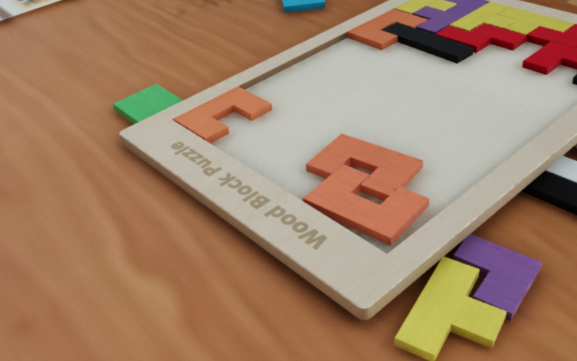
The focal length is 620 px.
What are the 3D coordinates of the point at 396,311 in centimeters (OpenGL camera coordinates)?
(4.0, -4.9, -23.1)

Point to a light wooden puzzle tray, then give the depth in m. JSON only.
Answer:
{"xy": [324, 93], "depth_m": 0.348}

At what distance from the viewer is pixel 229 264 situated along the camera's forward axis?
25.7cm

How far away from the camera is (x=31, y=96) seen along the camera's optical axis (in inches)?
14.97

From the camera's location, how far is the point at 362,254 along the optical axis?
239 millimetres

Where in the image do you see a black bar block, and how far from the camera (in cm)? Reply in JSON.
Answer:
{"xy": [463, 52], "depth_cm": 36.1}

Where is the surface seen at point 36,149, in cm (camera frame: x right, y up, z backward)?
(-13.6, 1.7, -33.4)

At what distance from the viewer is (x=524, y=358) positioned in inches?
8.34

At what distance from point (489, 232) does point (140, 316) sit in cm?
14.6

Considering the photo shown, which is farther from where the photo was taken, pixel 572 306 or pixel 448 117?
pixel 448 117

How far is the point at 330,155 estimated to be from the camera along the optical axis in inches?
11.49

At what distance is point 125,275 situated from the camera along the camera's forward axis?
0.257 m

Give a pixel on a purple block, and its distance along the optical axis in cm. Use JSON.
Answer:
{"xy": [503, 275], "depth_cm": 23.4}

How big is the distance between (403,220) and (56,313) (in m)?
0.142

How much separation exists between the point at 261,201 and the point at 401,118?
0.312ft

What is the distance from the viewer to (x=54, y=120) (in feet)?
1.169

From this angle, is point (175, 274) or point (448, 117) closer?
point (175, 274)

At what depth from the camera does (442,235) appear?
243 mm

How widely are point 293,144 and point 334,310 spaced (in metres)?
0.103

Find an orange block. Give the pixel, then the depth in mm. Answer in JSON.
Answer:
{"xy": [331, 200], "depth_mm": 266}
